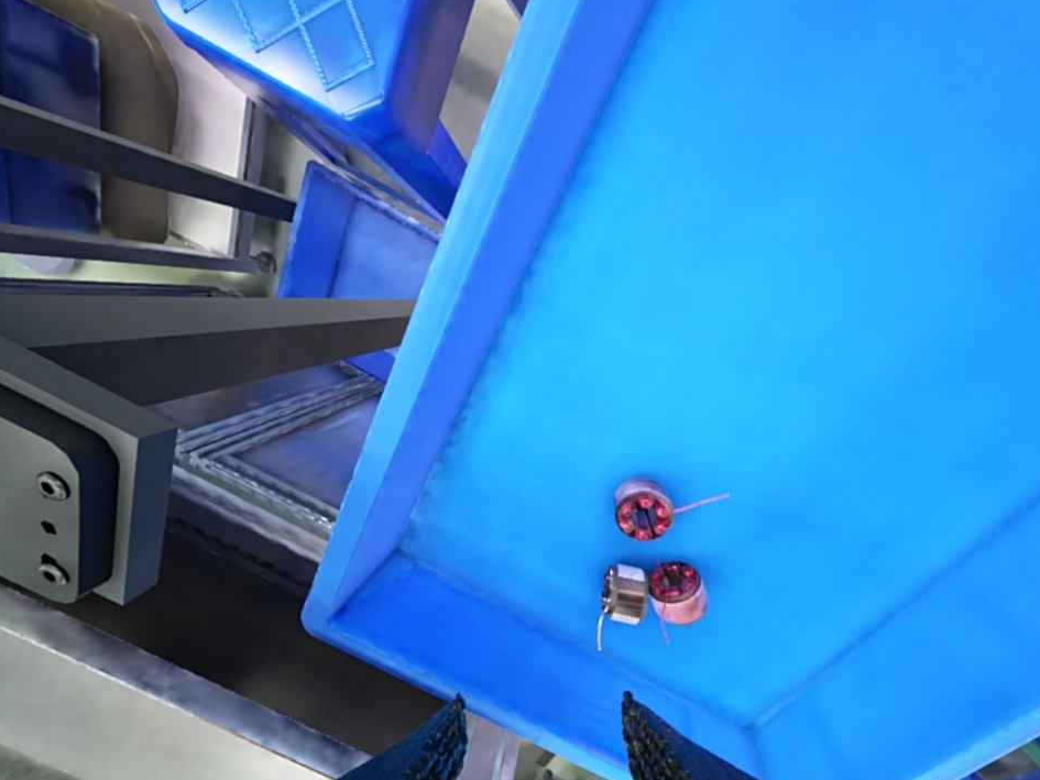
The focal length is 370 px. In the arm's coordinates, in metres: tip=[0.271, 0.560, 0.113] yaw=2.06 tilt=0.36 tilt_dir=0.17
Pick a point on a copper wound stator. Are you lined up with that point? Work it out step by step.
Copper wound stator: pixel (626, 605)
Where the gripper would land: (568, 503)
Error right in the image ≈ 0.041 m
Error up in the image ≈ -0.051 m
Image right, in the arm's axes = (cos(yaw), sin(yaw)) = (cos(2.06), sin(2.06)) = (-0.470, 0.883)
Image up, in the arm's axes = (-sin(yaw), cos(yaw)) = (-0.883, -0.470)
Move = error right · image right + error up · image up = 0.041 · (-0.470, 0.883) + (-0.051) · (-0.883, -0.470) = (0.026, 0.060) m
Goal = tip + move = (0.271, 0.560) + (0.026, 0.060) = (0.297, 0.620) m
Distance to move = √(0.026² + 0.060²) = 0.065 m
Lined up (within 0.02 m)? 0.065 ≥ 0.02, so no
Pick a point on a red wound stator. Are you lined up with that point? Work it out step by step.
Red wound stator: pixel (644, 526)
Where the gripper would land: (568, 503)
Error right in the image ≈ 0.050 m
Error up in the image ≈ 0.000 m
Image right, in the arm's axes = (cos(yaw), sin(yaw)) = (cos(2.06), sin(2.06)) = (-0.470, 0.883)
Image up, in the arm's axes = (-sin(yaw), cos(yaw)) = (-0.883, -0.470)
Move = error right · image right + error up · image up = 0.050 · (-0.470, 0.883) + 0.000 · (-0.883, -0.470) = (-0.024, 0.044) m
Goal = tip + move = (0.271, 0.560) + (-0.024, 0.044) = (0.247, 0.604) m
Distance to move = √((-0.024)² + 0.044²) = 0.050 m
Lined up (within 0.02 m)? 0.050 ≥ 0.02, so no
